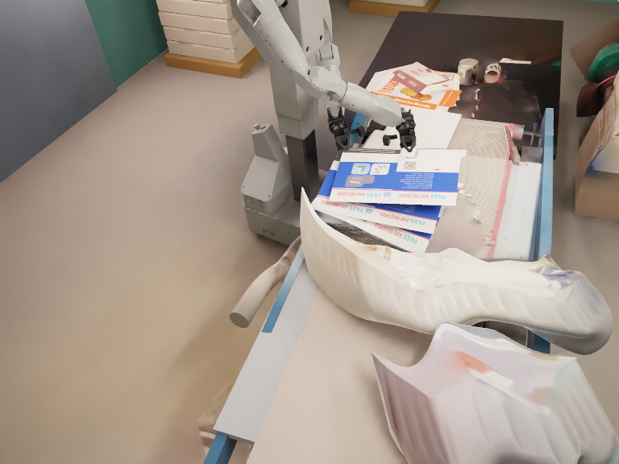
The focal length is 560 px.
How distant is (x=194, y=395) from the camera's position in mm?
2656

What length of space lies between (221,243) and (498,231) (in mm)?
1747

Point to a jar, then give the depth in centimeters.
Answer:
(463, 70), 330.1 centimeters

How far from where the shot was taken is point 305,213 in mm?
2144

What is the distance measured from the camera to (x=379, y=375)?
167.3 cm

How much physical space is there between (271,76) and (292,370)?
148.1cm

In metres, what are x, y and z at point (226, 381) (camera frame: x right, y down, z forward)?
(-0.405, 0.726, 2.698)

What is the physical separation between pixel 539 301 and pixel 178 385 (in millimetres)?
1762

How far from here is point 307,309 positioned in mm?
2004

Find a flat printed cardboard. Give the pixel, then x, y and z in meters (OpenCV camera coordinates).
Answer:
[421,240], at (0.426, 0.032, 2.117)

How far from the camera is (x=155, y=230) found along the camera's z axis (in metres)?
3.514

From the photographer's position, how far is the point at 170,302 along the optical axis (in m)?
3.083

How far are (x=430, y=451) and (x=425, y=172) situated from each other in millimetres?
1112

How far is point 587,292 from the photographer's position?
1716 mm

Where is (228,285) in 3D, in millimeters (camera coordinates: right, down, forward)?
(-457, 303, 3136)

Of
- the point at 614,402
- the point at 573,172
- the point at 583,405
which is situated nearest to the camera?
the point at 583,405

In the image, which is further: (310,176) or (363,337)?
(310,176)

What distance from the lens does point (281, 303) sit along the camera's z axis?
2.030 m
